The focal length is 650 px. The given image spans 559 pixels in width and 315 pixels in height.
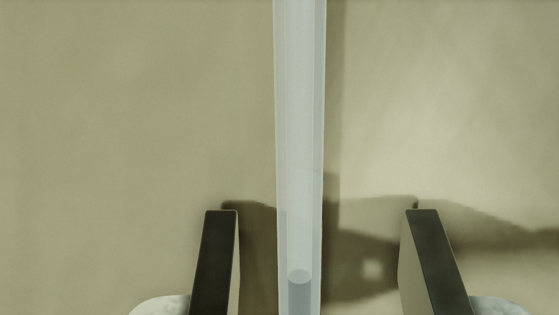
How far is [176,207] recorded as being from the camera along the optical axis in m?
0.152

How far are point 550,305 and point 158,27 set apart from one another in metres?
0.121

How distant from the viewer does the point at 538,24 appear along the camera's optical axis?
132mm

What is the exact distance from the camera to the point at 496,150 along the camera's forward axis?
0.477ft

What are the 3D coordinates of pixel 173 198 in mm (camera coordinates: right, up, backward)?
(-24, -10, -150)

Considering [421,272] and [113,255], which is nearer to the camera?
[421,272]

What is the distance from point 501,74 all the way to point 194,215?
75mm

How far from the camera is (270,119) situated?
0.462 feet

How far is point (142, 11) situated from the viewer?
0.129 meters

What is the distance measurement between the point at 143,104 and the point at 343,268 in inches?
2.50

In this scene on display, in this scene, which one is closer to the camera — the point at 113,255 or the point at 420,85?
the point at 420,85

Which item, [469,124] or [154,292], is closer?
[469,124]

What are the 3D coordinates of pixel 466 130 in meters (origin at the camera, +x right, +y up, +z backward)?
(0.041, 0.006, -0.143)

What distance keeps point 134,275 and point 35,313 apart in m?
0.029

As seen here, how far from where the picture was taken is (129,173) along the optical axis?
147mm

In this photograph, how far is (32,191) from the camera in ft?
0.488

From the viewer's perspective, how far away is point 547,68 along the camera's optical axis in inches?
5.36
